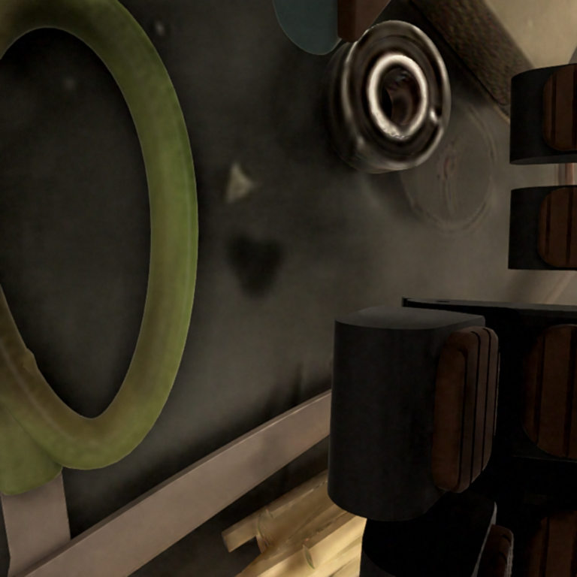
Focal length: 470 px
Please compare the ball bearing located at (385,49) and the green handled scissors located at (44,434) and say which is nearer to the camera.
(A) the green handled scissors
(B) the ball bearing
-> A
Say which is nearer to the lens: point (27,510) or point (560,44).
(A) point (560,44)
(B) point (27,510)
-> B
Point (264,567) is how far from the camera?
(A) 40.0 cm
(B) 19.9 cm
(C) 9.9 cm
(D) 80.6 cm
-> C
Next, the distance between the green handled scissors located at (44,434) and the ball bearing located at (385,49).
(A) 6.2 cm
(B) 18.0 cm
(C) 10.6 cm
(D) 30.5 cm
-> C
